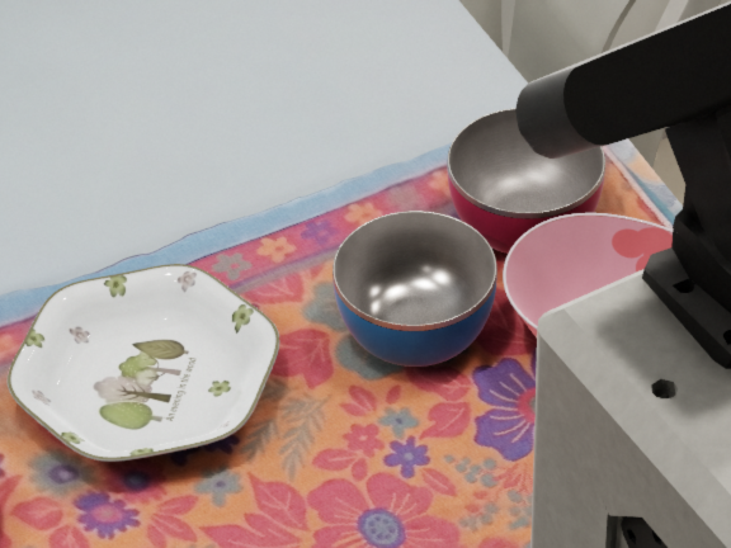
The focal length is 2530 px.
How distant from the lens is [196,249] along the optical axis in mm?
2005

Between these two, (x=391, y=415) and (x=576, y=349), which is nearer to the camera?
(x=576, y=349)

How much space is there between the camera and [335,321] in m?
1.942

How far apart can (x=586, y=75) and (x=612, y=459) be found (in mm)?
155

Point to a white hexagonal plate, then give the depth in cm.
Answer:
[95, 371], 190.3 cm

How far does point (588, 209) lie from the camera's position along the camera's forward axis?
195.2cm

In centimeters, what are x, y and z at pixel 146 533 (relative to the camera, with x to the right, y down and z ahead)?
(-15.6, 18.5, 179.7)

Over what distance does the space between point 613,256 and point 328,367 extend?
0.234 m

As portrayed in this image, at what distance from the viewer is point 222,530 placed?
70.79 inches

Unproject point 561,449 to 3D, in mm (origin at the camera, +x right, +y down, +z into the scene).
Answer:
(78, 70, 1004)

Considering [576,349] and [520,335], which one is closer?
[576,349]

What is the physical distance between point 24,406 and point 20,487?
0.059m

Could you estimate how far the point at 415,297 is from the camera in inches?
76.41

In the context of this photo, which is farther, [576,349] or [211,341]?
[211,341]

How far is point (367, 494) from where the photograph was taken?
181.8cm

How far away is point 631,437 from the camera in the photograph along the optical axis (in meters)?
0.941

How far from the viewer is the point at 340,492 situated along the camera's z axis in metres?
1.819

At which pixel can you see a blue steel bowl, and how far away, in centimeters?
[399,307], 193.4 centimeters

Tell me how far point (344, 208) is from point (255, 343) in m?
0.189
